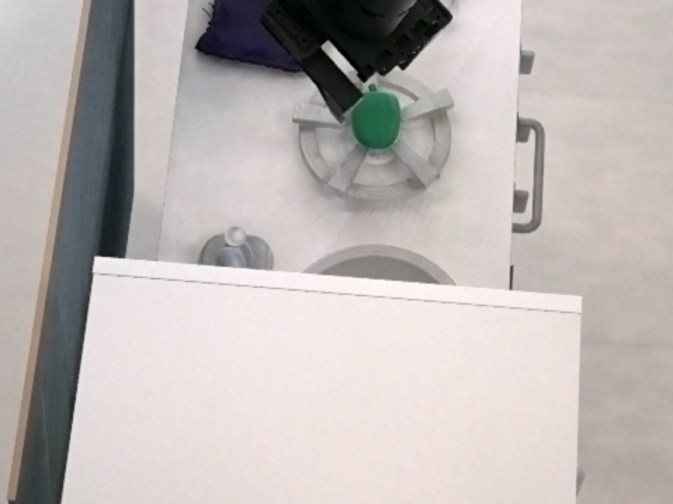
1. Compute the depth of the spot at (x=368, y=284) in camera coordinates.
1.30 meters
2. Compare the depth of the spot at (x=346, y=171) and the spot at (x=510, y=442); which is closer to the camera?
The spot at (x=510, y=442)
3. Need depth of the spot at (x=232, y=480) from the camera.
1.24 meters
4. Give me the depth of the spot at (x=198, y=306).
1.29 meters
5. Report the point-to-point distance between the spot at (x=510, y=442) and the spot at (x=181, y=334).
0.21 meters
